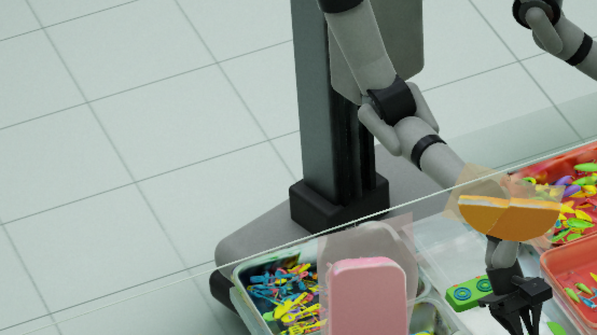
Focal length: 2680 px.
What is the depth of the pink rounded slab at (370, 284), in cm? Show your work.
Real size: about 16.2 cm
Endpoints: (319, 290), (417, 280)
Size in pixels = sqrt((417 - 319)^2 + (290 - 280)^2) = 99 px
Distance = focal length * real size / size in pixels = 2680 * 16.2 / 99 = 438.5 cm
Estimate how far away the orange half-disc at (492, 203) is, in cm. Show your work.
Real size: about 17.5 cm
Endpoints: (450, 195), (558, 217)
Size in pixels = sqrt((558 - 450)^2 + (217 - 195)^2) = 110 px
Distance = focal length * real size / size in pixels = 2680 * 17.5 / 110 = 426.4 cm
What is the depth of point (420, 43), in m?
4.863
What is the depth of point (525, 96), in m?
5.815
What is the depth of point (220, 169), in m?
5.681
